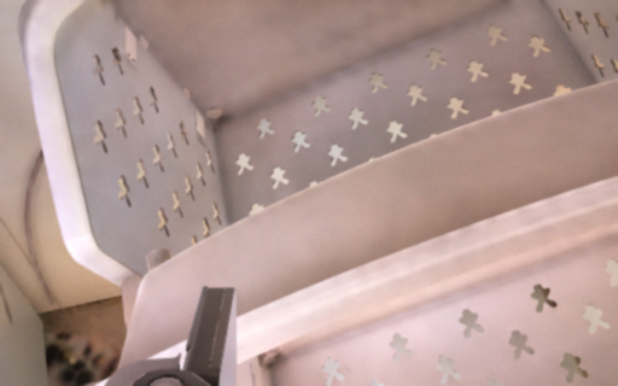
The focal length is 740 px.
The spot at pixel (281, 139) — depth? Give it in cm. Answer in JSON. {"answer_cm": 62.1}
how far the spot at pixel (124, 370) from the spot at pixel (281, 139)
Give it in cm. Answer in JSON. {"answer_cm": 50.4}
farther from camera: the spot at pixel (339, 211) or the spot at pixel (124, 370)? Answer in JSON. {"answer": "spot at pixel (339, 211)"}
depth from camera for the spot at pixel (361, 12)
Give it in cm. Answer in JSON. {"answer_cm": 57.4}
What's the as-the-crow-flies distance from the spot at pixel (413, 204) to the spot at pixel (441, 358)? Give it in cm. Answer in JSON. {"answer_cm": 67.5}
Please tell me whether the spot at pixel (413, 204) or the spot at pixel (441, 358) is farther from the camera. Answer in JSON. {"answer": "spot at pixel (441, 358)"}
